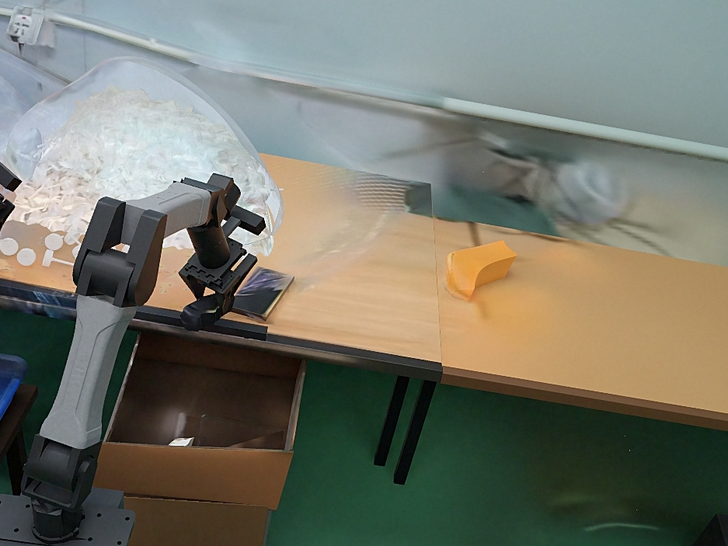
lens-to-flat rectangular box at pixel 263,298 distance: 151 centimeters
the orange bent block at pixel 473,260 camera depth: 167 centimeters
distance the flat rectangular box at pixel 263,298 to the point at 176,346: 27 centimeters
